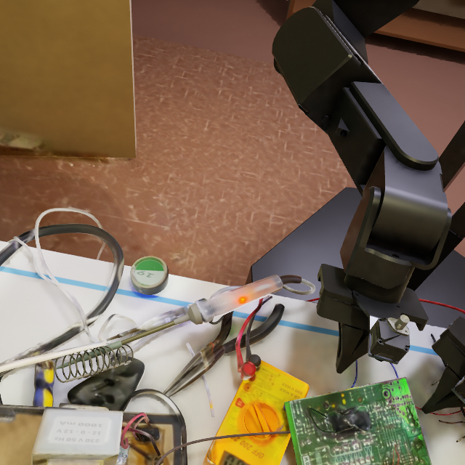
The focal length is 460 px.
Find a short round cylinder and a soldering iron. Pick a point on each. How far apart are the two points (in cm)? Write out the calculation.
Short round cylinder: pixel (157, 277), depth ≈ 59.5 cm
Soldering iron: pixel (266, 287), depth ≈ 52.2 cm
Offset in the image plane ≈ 13.7 cm
Depth offset = 59.5 - 52.2 = 7.3 cm
Distance = sqrt(offset in the image plane^2 + depth offset^2) = sqrt(13.7^2 + 7.3^2) = 15.5 cm
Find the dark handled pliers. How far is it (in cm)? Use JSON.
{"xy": [211, 354], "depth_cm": 55.7}
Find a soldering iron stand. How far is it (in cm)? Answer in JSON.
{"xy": [109, 383], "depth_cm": 51.9}
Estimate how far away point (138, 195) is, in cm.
172.2
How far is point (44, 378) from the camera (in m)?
0.504
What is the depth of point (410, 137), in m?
0.453
